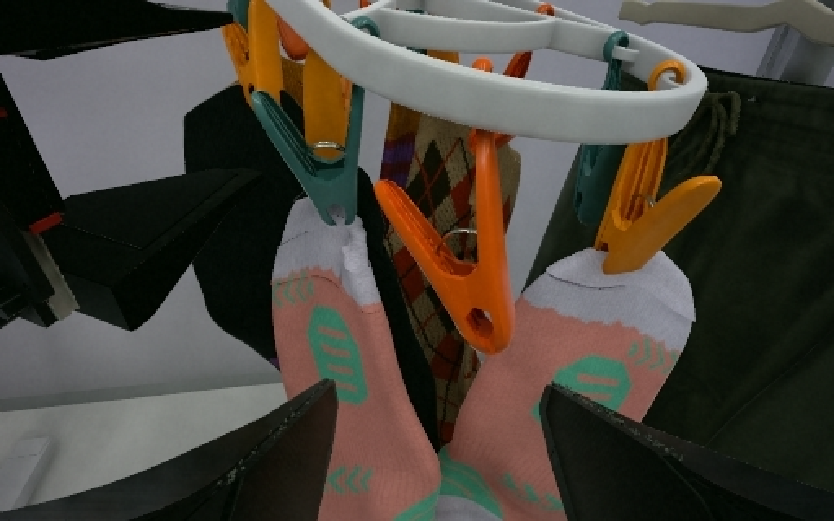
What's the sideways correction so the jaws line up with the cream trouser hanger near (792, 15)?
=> 7.9 in right, approximately.
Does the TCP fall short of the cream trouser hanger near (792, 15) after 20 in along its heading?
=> No.
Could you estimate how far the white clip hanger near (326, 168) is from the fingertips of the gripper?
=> Around 3.6 in to the white clip hanger near (326, 168).
